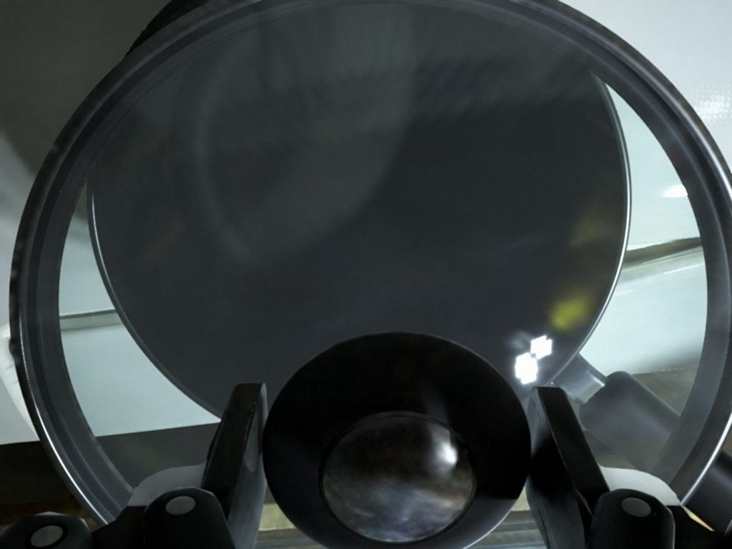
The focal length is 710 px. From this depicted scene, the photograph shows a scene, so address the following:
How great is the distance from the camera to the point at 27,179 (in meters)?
0.358

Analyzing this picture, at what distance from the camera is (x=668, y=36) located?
1.093ft

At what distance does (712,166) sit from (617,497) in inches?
3.50

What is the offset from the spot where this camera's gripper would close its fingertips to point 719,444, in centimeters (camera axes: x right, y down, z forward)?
(8.8, 1.4, 3.0)

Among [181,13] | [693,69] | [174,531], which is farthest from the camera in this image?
[693,69]

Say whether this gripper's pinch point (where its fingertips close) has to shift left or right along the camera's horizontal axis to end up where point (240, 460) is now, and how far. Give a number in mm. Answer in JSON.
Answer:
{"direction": "left", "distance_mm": 28}

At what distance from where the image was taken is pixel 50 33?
0.333 metres

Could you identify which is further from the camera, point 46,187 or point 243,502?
point 46,187

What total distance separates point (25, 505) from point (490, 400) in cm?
60.7

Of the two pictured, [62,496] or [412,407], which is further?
[62,496]

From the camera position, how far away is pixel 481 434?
134 millimetres

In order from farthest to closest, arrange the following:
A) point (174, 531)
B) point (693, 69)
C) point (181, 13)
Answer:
point (693, 69)
point (181, 13)
point (174, 531)

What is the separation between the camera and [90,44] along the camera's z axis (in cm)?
33.5

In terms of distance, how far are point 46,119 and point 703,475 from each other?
0.319 meters

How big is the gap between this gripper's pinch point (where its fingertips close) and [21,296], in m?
0.097

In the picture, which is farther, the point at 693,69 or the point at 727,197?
the point at 693,69

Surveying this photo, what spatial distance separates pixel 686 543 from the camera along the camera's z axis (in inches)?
4.33

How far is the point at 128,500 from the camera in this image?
0.396 feet

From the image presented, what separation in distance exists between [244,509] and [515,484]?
5.4cm

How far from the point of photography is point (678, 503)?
11.9 cm

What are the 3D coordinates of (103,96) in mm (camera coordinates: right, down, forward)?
(-59, -40, 159)

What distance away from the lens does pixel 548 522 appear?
13.2 cm

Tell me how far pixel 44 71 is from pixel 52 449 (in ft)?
0.713

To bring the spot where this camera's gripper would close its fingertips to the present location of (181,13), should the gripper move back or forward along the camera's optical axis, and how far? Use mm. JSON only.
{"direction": "forward", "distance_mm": 70}

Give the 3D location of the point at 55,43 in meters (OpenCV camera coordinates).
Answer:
(-0.146, -0.109, 0.335)

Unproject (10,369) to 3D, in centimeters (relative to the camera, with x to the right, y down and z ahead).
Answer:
(-22.0, 5.9, 44.0)

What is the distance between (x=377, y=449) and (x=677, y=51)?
0.936 ft
